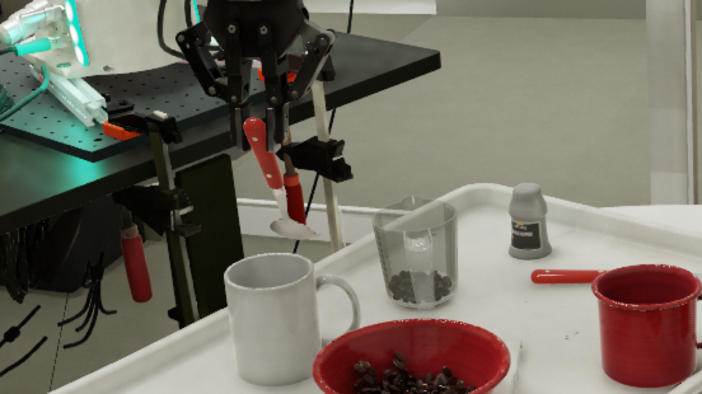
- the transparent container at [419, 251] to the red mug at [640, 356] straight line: 0.8 feet
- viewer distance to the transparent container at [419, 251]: 5.3 feet
